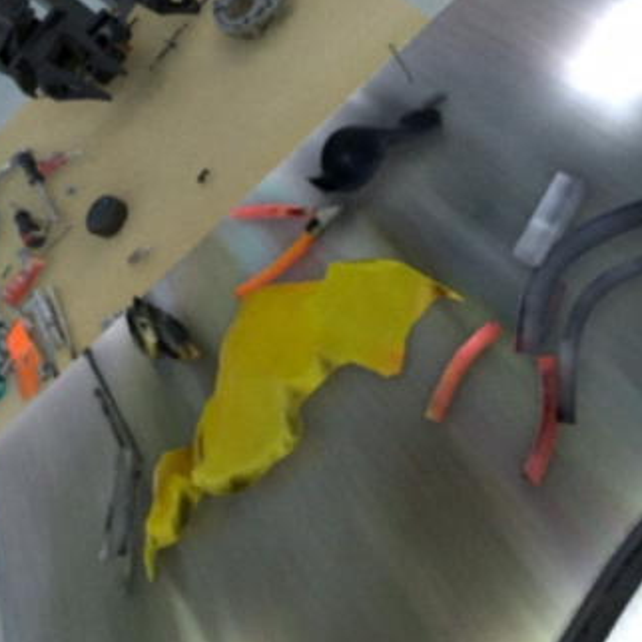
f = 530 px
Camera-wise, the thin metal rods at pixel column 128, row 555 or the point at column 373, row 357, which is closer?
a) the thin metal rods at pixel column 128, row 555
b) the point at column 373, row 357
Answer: b
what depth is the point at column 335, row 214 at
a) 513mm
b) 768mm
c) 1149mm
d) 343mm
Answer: a
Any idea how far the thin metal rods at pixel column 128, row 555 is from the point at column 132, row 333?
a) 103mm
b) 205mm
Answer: b
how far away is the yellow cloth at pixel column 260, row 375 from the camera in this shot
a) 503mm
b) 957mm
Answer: a
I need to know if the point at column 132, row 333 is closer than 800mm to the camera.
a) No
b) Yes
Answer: b
